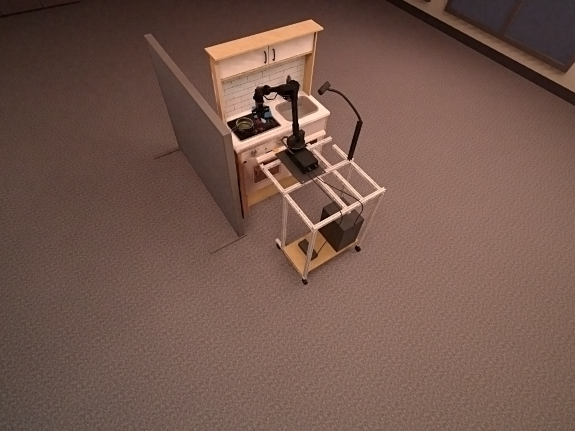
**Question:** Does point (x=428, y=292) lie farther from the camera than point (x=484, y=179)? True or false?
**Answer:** False

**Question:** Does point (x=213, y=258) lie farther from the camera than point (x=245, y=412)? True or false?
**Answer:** True

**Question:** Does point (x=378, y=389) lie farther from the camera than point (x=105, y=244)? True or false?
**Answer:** False

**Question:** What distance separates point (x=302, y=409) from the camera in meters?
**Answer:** Roughly 1.62 m

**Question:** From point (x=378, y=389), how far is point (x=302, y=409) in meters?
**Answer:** Roughly 0.42 m

